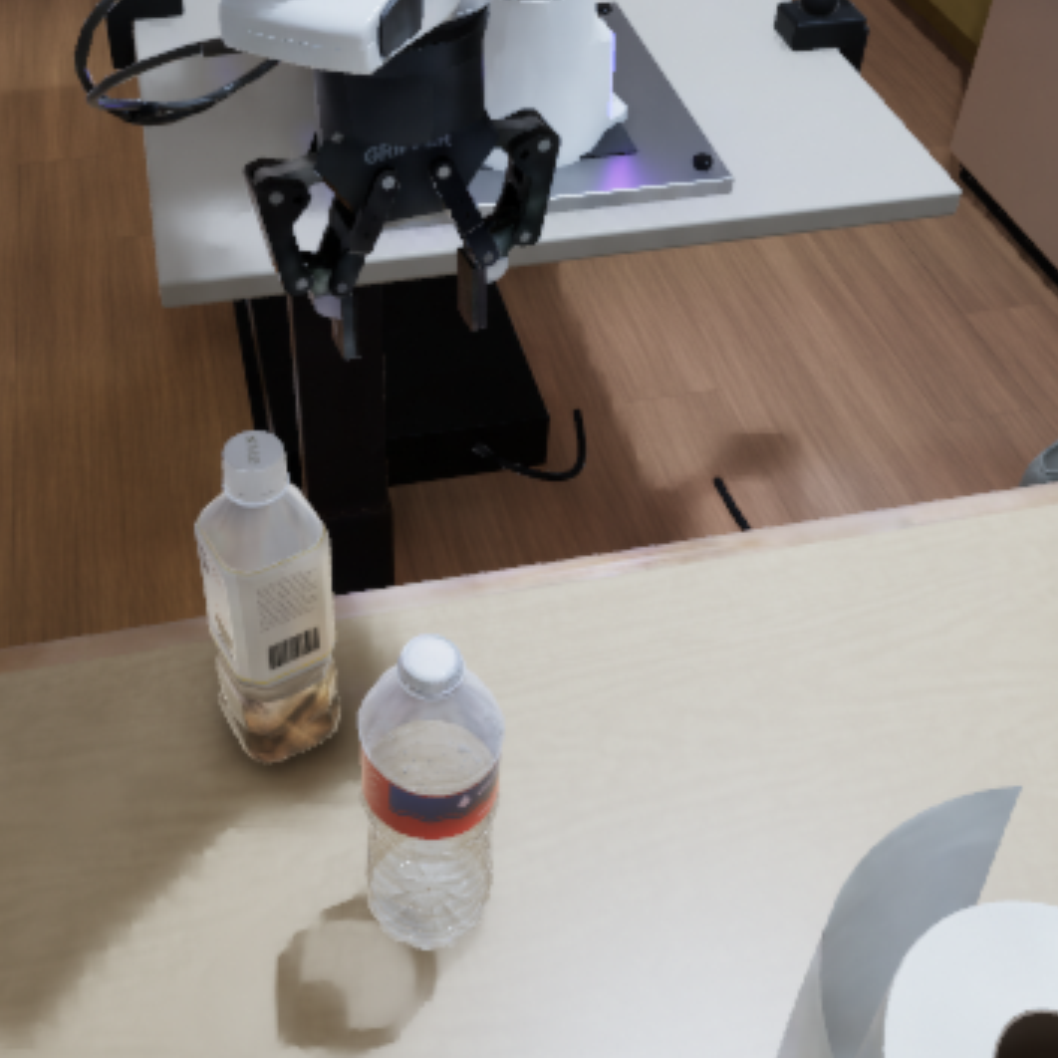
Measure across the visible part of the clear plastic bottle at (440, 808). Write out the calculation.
True size: about 6.4 cm
Opposite edges: (362, 808), (499, 808)
Apparent size = 499 - 362 = 137 px
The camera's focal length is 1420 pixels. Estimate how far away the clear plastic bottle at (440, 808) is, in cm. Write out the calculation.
Depth = focal length * true size / apparent size = 1420 * 6.4 / 137 = 66.3 cm
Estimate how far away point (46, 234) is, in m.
2.503
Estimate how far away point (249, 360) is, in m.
2.089
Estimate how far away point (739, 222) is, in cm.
111.3
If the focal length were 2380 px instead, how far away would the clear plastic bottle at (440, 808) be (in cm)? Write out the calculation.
Depth = focal length * true size / apparent size = 2380 * 6.4 / 137 = 111.2 cm
